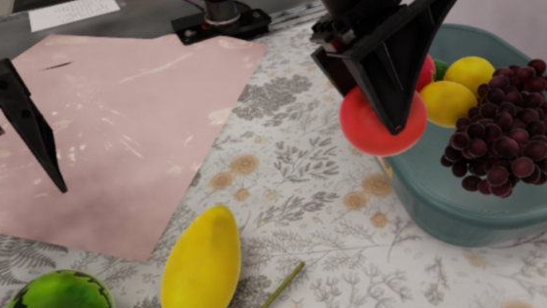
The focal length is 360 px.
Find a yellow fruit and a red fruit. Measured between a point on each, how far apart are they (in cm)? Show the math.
Yellow fruit: at (208, 288), depth ≈ 31.4 cm
Red fruit: at (353, 121), depth ≈ 30.3 cm
Offset across the image ≈ 19.1 cm
Depth offset = 31.4 - 30.3 = 1.1 cm
Distance = sqrt(offset across the image^2 + depth offset^2) = sqrt(19.1^2 + 1.1^2) = 19.1 cm
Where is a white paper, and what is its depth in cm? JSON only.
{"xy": [74, 11], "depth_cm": 93.5}
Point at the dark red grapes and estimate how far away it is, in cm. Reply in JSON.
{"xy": [518, 136], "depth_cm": 36.5}
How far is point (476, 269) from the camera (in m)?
0.371
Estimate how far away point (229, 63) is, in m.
0.690
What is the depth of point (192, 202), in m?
0.457
